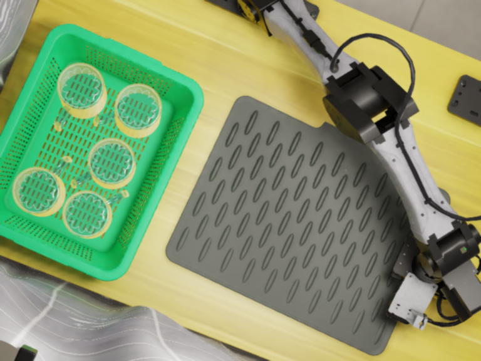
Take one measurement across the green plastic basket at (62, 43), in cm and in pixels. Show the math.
True span ≈ 35.0 cm
Edge pixels: (40, 254), (134, 49)
Span in the image = √((134 − 40)² + (254 − 49)²) = 226 px
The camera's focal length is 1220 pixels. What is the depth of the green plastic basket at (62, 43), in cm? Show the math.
Depth = focal length × true span / span in the image = 1220 × 35.0 / 226 = 188.9 cm
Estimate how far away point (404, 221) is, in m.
2.044
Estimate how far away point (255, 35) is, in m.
2.040
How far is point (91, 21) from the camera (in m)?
2.016
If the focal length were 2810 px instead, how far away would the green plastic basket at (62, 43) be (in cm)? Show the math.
Depth = focal length × true span / span in the image = 2810 × 35.0 / 226 = 435.2 cm
